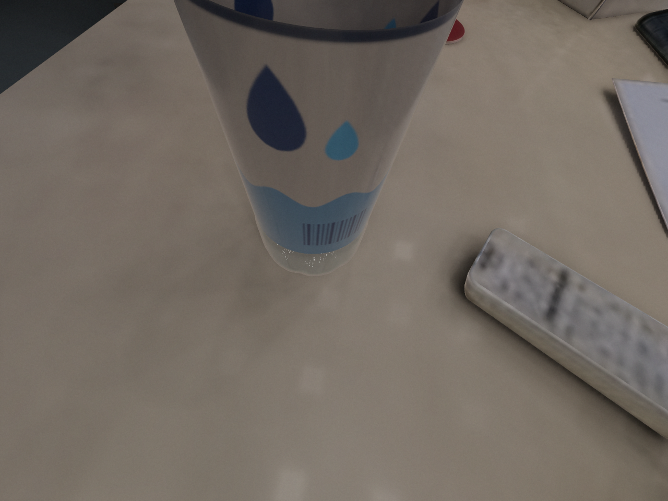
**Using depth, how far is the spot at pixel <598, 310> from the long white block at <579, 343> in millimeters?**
26 mm

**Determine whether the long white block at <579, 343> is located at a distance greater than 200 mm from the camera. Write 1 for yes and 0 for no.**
0

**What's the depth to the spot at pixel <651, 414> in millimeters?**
117 mm

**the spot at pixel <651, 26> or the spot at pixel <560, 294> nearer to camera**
the spot at pixel <560, 294>

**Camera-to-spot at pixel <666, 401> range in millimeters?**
113 mm

